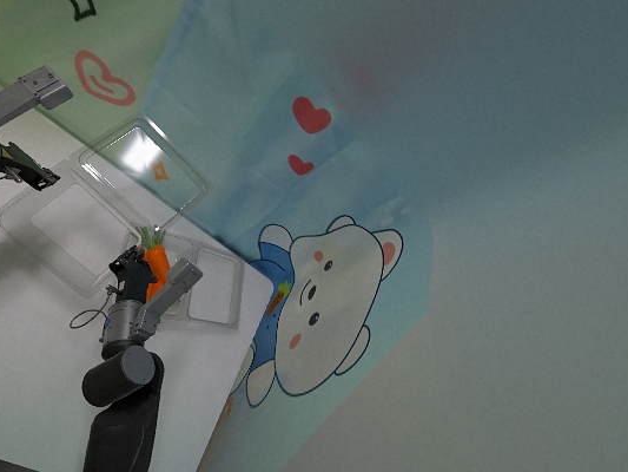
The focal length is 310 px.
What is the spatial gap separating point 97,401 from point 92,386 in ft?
0.077

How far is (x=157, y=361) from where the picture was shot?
1.563 ft

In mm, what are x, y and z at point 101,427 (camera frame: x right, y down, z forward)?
(-292, 260, 401)

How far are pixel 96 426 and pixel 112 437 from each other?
2.8 centimetres

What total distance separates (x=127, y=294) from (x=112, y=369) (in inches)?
5.43

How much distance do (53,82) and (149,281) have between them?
1.143 ft

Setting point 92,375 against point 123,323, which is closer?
point 92,375

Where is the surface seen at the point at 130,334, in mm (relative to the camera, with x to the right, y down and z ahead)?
(-290, 153, 459)

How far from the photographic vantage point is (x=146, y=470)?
46.1cm

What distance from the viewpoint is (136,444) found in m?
0.423

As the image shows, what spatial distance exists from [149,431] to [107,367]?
0.129 m

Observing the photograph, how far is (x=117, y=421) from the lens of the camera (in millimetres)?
415

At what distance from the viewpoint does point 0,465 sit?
2.589 ft

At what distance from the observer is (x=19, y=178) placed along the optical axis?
0.440m

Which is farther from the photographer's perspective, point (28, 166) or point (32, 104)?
point (28, 166)

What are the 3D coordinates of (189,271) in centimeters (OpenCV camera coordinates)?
(-21.3, 6.0, 49.5)

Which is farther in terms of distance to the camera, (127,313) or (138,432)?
(127,313)

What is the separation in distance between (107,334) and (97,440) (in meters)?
0.139

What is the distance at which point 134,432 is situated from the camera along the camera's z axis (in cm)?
42.1

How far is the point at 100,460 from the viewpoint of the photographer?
0.394m

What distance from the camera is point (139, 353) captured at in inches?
17.51
